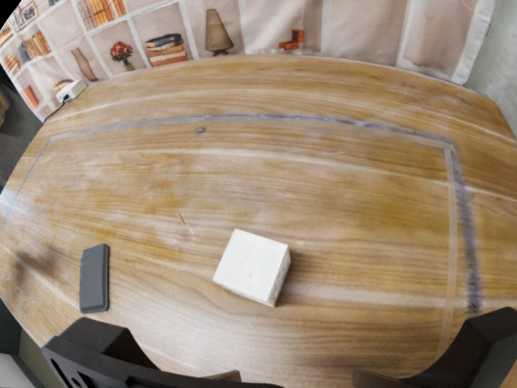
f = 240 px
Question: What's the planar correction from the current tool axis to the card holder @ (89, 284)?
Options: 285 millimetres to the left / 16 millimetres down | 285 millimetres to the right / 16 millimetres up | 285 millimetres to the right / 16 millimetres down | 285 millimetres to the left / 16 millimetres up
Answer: 285 millimetres to the left / 16 millimetres down

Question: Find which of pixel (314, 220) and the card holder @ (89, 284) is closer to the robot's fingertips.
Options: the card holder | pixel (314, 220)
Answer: pixel (314, 220)

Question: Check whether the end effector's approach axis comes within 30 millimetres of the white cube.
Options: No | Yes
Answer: No

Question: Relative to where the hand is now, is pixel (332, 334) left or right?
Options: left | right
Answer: right

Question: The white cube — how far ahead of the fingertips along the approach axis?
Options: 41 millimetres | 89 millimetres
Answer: 89 millimetres

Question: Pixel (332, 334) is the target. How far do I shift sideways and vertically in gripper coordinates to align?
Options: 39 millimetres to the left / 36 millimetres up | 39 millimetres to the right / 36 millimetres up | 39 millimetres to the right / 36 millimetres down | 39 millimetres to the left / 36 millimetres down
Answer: 39 millimetres to the right / 36 millimetres down

